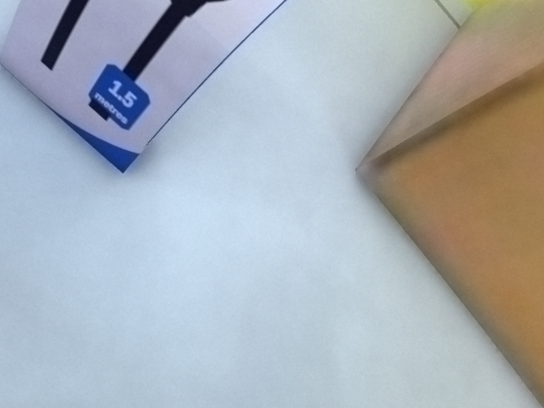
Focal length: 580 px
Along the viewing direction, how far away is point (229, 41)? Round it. approx. 14 centimeters
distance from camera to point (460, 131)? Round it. approx. 23 centimeters
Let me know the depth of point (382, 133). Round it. approx. 30 centimeters
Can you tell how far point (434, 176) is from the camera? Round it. approx. 25 centimeters
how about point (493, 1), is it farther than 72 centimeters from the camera no
